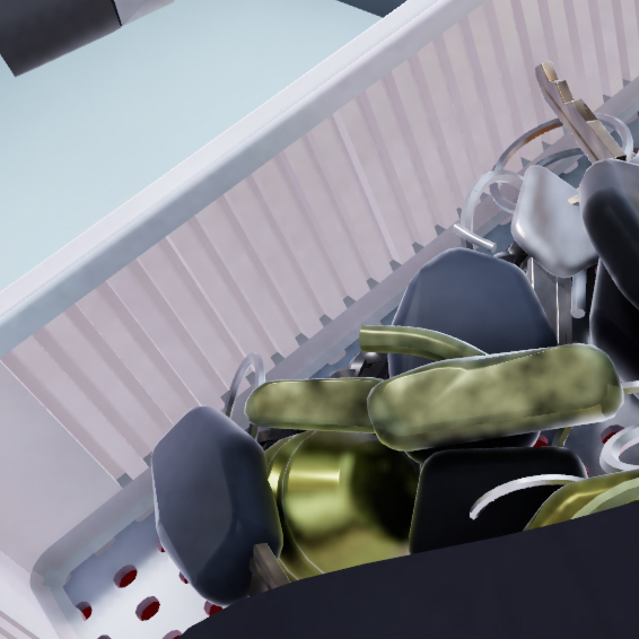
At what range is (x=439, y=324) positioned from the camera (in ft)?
0.465

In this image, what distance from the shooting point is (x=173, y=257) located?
6.22 inches

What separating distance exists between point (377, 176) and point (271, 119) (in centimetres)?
2.4

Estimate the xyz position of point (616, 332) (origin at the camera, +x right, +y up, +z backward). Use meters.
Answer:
(0.047, -0.002, -0.140)

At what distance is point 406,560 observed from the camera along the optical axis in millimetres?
76

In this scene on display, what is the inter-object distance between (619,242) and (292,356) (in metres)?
0.072

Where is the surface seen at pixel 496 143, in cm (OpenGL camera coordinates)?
(3.6, 3.5, -18.5)

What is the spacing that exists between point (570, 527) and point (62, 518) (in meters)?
0.111

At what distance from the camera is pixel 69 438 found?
0.157 m

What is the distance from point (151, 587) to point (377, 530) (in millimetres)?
54

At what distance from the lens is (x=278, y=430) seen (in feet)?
0.525

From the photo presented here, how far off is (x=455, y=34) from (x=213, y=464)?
0.089 metres

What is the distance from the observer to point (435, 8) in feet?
0.535

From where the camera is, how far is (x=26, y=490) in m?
0.157

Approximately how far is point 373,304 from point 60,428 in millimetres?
63

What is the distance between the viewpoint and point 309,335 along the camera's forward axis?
0.580 feet

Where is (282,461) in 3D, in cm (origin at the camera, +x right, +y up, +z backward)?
(-0.5, -2.0, -12.7)

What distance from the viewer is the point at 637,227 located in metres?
0.124
